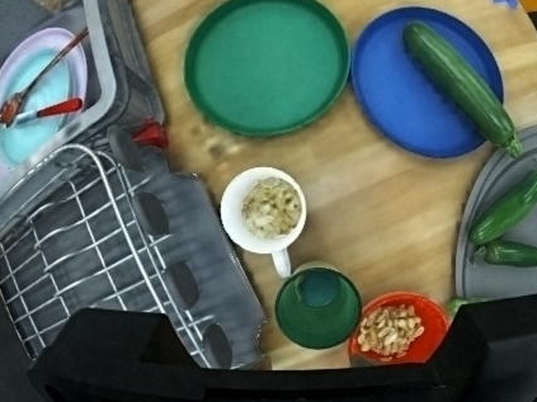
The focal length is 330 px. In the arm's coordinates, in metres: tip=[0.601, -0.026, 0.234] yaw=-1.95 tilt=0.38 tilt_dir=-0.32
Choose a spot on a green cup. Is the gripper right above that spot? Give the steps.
Green cup: pixel (339, 315)
Spot straight below the gripper: (311, 270)
Offset right in the picture ≈ 0.027 m
Offset up in the picture ≈ -0.039 m
Picture right, in the arm's axes = (cos(yaw), sin(yaw)) = (cos(-1.95), sin(-1.95)) = (-0.370, -0.929)
Picture up, in the arm's axes = (-sin(yaw), cos(yaw)) = (0.929, -0.370)
Move = offset right × picture right + offset up × picture up = 0.027 × (-0.370, -0.929) + (-0.039) × (0.929, -0.370) = (-0.046, -0.011) m
Target = tip + move = (0.601, -0.026) + (-0.046, -0.011) = (0.555, -0.037) m
Length of the move = √((-0.046)² + (-0.011)²) = 0.047 m
Lined up (within 0.02 m)? 0.047 ≥ 0.02, so no
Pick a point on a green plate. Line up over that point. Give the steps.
Green plate: pixel (296, 65)
Spot straight below the gripper: (311, 270)
Offset right in the picture ≈ -0.010 m
Offset up in the picture ≈ 0.230 m
Picture right, in the arm's axes = (cos(yaw), sin(yaw)) = (cos(-1.95), sin(-1.95)) = (-0.370, -0.929)
Picture up, in the arm's axes = (-sin(yaw), cos(yaw)) = (0.929, -0.370)
Move = offset right × picture right + offset up × picture up = -0.010 × (-0.370, -0.929) + 0.230 × (0.929, -0.370) = (0.217, -0.076) m
Target = tip + move = (0.601, -0.026) + (0.217, -0.076) = (0.818, -0.102) m
Length of the move = √(0.217² + (-0.076)²) = 0.230 m
Lined up before moving (within 0.02 m)? 0.230 ≥ 0.02, so no
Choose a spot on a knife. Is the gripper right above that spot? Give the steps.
Knife: pixel (69, 104)
Spot straight below the gripper: (311, 270)
Offset right in the picture ≈ -0.285 m
Offset up in the picture ≈ 0.207 m
Picture right, in the arm's axes = (cos(yaw), sin(yaw)) = (cos(-1.95), sin(-1.95)) = (-0.370, -0.929)
Picture up, in the arm's axes = (-sin(yaw), cos(yaw)) = (0.929, -0.370)
Move = offset right × picture right + offset up × picture up = -0.285 × (-0.370, -0.929) + 0.207 × (0.929, -0.370) = (0.298, 0.188) m
Target = tip + move = (0.601, -0.026) + (0.298, 0.188) = (0.899, 0.162) m
Length of the move = √(0.298² + 0.188²) = 0.352 m
Lined up (within 0.02 m)? 0.352 ≥ 0.02, so no
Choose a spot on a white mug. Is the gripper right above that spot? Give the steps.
White mug: pixel (234, 201)
Spot straight below the gripper: (311, 270)
Offset right in the picture ≈ -0.070 m
Offset up in the picture ≈ 0.079 m
Picture right, in the arm's axes = (cos(yaw), sin(yaw)) = (cos(-1.95), sin(-1.95)) = (-0.370, -0.929)
Picture up, in the arm's axes = (-sin(yaw), cos(yaw)) = (0.929, -0.370)
Move = offset right × picture right + offset up × picture up = -0.070 × (-0.370, -0.929) + 0.079 × (0.929, -0.370) = (0.099, 0.036) m
Target = tip + move = (0.601, -0.026) + (0.099, 0.036) = (0.700, 0.010) m
Length of the move = √(0.099² + 0.036²) = 0.105 m
Lined up (within 0.02 m)? 0.105 ≥ 0.02, so no
